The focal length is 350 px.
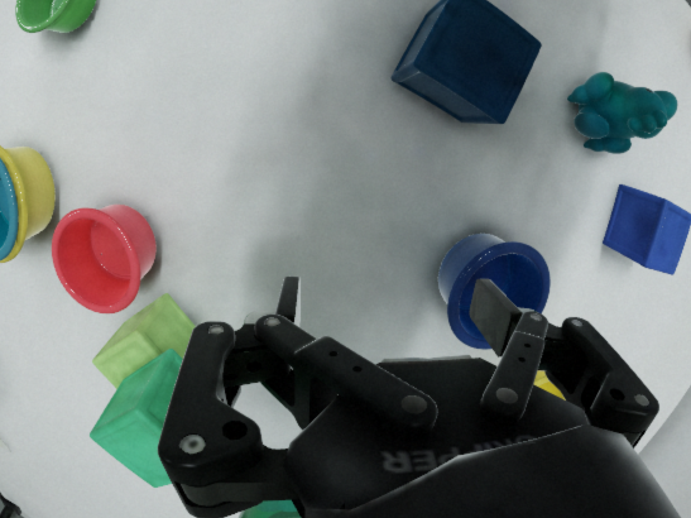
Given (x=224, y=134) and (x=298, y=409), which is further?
(x=224, y=134)

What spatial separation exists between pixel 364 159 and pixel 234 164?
0.261 ft

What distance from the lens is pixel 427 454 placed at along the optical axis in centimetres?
6.8

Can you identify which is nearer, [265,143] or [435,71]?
[435,71]

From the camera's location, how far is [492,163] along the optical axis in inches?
8.42

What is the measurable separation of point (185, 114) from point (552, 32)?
0.256 m

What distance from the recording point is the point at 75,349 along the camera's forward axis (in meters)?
0.239

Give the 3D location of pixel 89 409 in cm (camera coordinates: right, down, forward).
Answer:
(-26.0, 15.6, 26.6)

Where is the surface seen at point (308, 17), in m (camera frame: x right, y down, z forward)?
(-0.020, -0.143, 0.172)

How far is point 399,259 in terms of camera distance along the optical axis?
9.17 inches

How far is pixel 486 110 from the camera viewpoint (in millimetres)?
149

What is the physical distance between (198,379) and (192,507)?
0.112 ft

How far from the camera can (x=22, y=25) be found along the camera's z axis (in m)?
0.114

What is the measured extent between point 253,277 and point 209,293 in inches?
1.39

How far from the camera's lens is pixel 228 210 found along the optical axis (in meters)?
0.211

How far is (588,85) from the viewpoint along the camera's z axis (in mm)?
178
